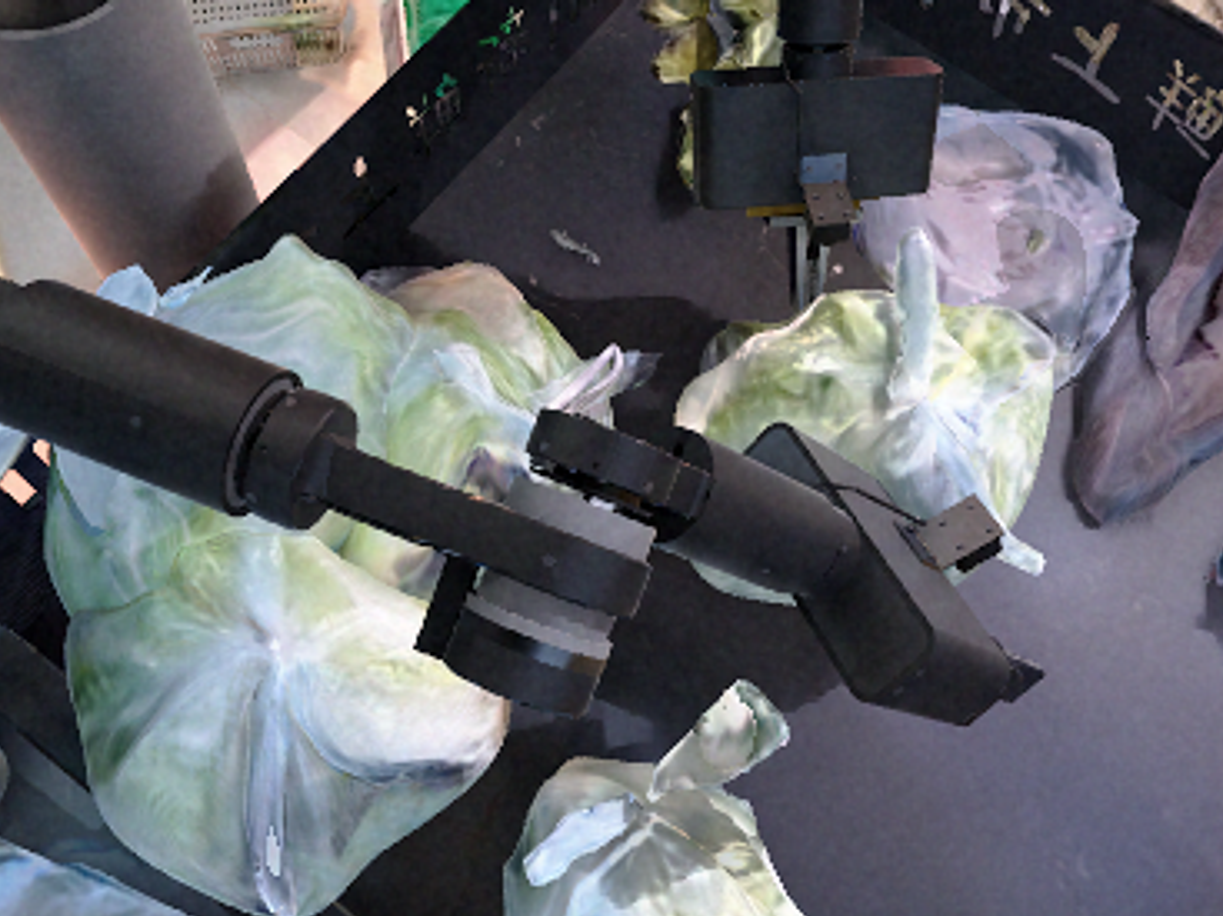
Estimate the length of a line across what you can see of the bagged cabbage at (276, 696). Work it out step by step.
Real size ≈ 18.8 cm
Edges: (113, 832), (401, 593)
Size in the image = √((401 - 113)² + (832 - 593)²) = 374 px
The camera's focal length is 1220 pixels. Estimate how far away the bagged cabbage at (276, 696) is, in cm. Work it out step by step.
Distance = focal length · real size / size in the image = 1220 · 18.8 / 374 = 61.3 cm
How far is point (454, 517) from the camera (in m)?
0.430
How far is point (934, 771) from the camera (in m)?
0.758
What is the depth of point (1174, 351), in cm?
84.8
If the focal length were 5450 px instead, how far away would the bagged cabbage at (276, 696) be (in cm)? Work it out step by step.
Distance = focal length · real size / size in the image = 5450 · 18.8 / 374 = 274.0 cm
